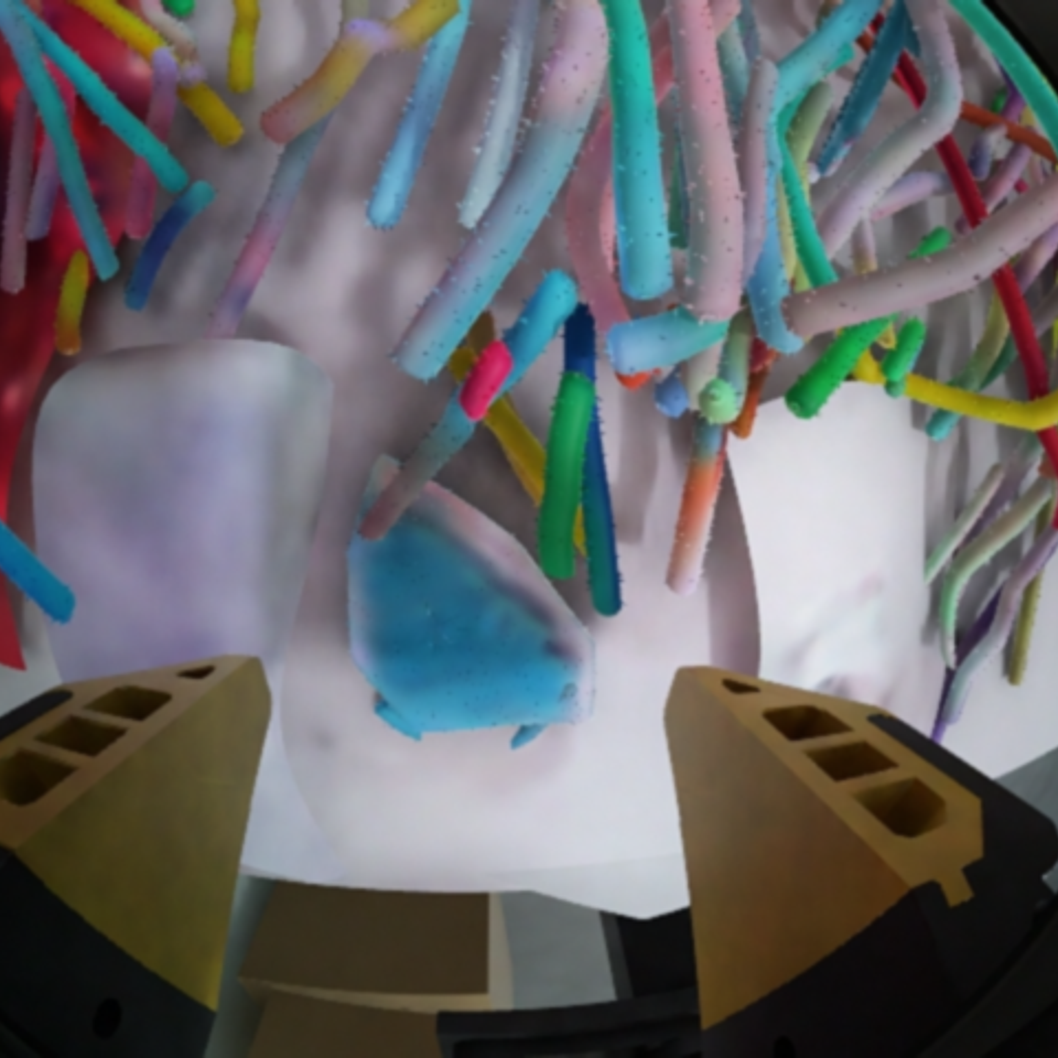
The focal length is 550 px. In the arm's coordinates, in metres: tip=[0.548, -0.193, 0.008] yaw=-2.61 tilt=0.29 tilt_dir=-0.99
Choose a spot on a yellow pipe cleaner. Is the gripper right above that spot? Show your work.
Yellow pipe cleaner: pixel (241, 78)
Where the gripper would land: (468, 631)
Gap right in the picture ≈ -0.056 m
Gap up in the picture ≈ 0.132 m
Picture right, in the arm's axes = (cos(yaw), sin(yaw)) = (cos(-2.61), sin(-2.61)) = (-0.862, -0.507)
Picture up, in the arm's axes = (-sin(yaw), cos(yaw)) = (0.507, -0.862)
Move = gap right × picture right + gap up × picture up = -0.056 × (-0.862, -0.507) + 0.132 × (0.507, -0.862) = (0.115, -0.085) m
New position = tip + move = (0.548, -0.193) + (0.115, -0.085) = (0.663, -0.278) m
Distance to move = √(0.115² + (-0.085)²) = 0.143 m
Lined up (within 0.02 m)? 0.143 ≥ 0.02, so no
